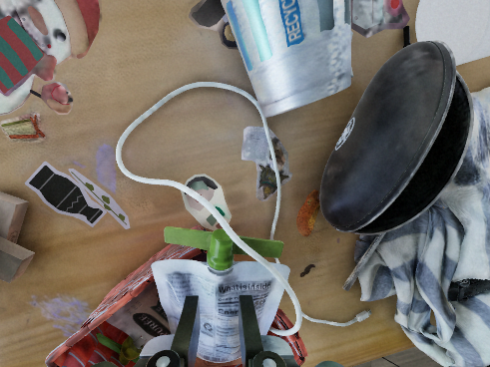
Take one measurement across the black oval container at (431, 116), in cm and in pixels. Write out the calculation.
True size ≈ 9.8 cm
Edge pixels: (352, 115), (457, 171)
Size in the image = sqrt((457 - 352)^2 + (171 - 115)^2) = 119 px
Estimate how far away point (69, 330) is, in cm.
22.5
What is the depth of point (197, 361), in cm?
20.5
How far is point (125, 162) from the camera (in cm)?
19.7
